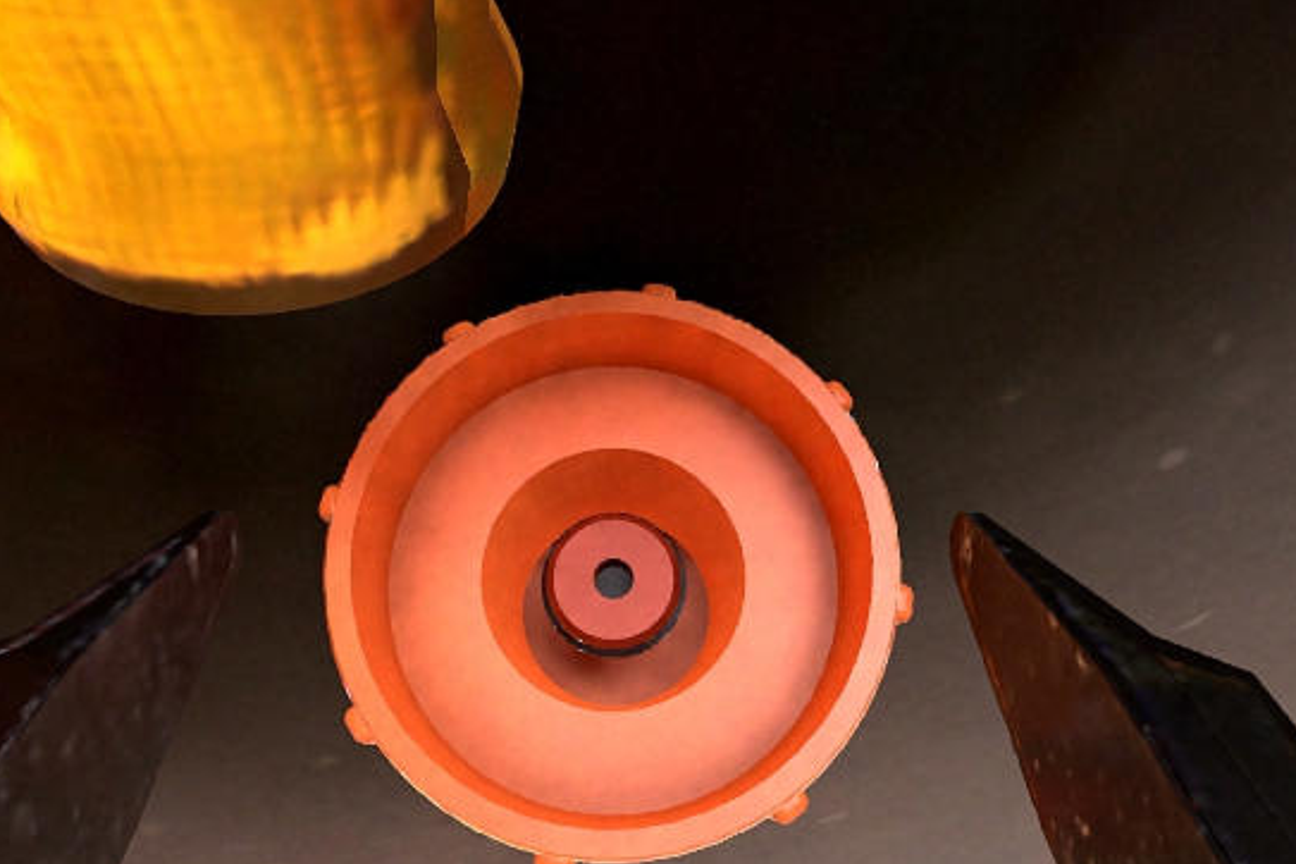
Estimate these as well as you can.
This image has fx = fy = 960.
- the orange adapter cap width estimate: 60 mm.
- the orange adapter cap z-depth: 118 mm.
